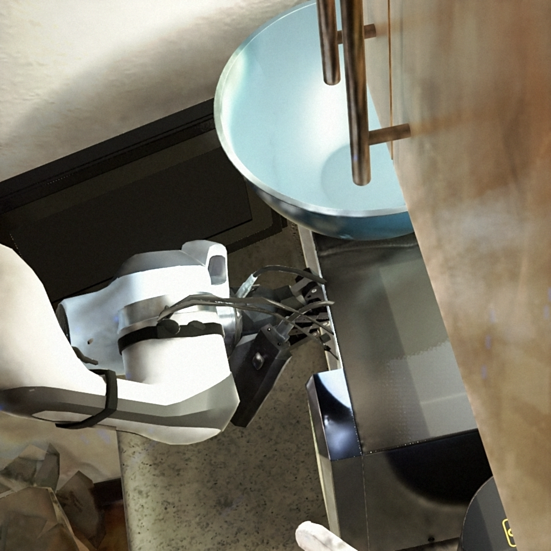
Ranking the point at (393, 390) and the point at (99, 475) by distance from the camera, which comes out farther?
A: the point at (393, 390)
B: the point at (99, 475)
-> B
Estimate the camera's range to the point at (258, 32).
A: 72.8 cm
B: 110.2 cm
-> B
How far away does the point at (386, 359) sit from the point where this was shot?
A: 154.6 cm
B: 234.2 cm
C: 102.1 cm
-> C
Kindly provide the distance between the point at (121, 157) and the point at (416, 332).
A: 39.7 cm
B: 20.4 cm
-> A
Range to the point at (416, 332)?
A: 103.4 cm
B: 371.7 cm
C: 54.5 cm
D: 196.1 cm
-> A
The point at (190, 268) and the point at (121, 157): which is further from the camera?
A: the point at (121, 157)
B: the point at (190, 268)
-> A
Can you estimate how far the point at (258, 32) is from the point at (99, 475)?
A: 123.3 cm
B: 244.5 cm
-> A
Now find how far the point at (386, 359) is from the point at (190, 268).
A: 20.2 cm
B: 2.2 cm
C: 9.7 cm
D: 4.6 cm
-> A
